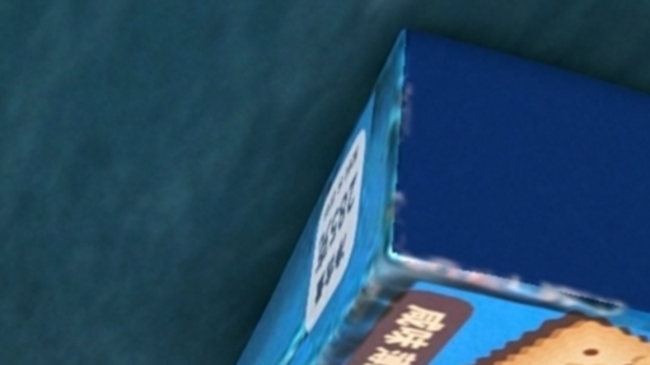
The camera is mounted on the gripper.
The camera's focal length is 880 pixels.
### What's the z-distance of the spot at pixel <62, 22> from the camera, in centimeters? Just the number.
16.6

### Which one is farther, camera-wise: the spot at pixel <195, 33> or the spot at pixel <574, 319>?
spot at pixel <195, 33>

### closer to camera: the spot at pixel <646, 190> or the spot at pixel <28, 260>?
spot at pixel <646, 190>

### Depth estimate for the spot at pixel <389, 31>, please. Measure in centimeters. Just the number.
15.8

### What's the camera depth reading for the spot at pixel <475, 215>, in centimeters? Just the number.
13.4

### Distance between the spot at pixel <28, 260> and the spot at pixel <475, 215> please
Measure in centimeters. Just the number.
14.0

